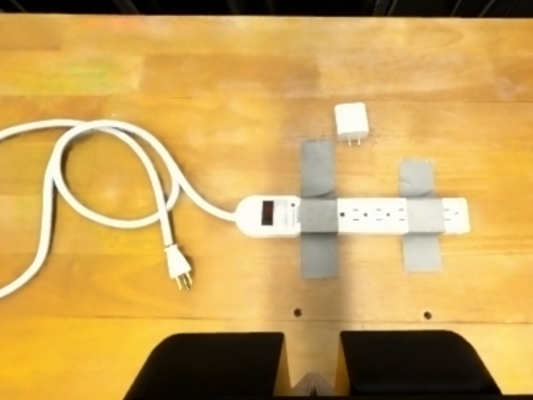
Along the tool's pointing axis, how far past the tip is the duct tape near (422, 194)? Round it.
28 centimetres in the pointing direction.
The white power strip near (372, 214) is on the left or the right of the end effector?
Hmm, right.
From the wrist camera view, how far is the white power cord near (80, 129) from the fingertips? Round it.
My estimate: 44 centimetres.
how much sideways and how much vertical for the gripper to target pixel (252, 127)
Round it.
Translate 8 centimetres to the left and 7 centimetres up.
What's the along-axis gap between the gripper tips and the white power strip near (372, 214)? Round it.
Roughly 25 centimetres ahead of the tips.
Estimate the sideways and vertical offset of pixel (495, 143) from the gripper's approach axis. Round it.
Aligning the claw with pixel (495, 143) in the gripper frame takes 26 centimetres to the right and 5 centimetres up.
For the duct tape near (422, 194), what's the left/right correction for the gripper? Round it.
Close to 15 centimetres to the right.
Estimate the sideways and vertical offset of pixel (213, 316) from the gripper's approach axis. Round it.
To line the gripper up with pixel (213, 316) in its own frame, it should move 12 centimetres to the left and 14 centimetres down.
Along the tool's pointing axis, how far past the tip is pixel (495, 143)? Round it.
Pixel (495, 143) is 33 centimetres ahead.
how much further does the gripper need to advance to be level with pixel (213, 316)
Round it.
Something like 20 centimetres.
